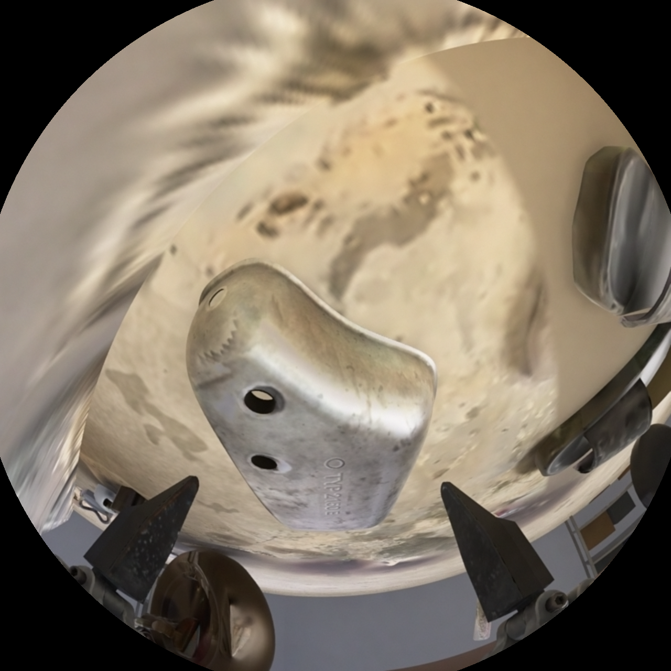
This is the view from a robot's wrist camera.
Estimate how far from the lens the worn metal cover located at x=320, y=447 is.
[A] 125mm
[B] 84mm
B
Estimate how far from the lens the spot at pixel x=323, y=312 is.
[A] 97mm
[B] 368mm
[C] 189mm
A
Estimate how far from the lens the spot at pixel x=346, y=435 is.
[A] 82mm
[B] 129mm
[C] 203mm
A
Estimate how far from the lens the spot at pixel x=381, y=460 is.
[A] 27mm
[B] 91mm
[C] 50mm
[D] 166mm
B
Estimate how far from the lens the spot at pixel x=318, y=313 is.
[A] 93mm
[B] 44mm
A
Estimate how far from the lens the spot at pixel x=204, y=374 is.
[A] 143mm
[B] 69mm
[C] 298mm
B
